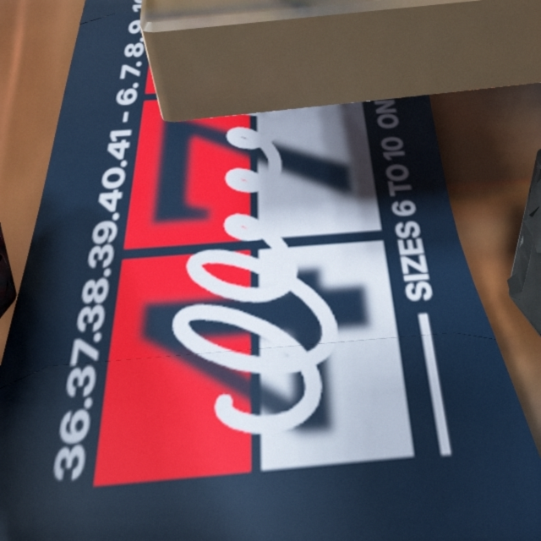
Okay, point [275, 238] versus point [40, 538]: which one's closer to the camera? That's point [40, 538].
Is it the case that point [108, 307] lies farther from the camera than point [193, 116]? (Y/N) Y
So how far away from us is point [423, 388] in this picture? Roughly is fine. Estimated at 9 centimeters.
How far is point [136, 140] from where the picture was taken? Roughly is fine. It's roughly 11 centimeters from the lens.
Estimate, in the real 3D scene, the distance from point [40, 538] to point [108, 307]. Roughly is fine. Roughly 3 centimeters.
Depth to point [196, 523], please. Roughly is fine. I'd say 8 centimeters.
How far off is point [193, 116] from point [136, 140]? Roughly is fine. About 5 centimeters.
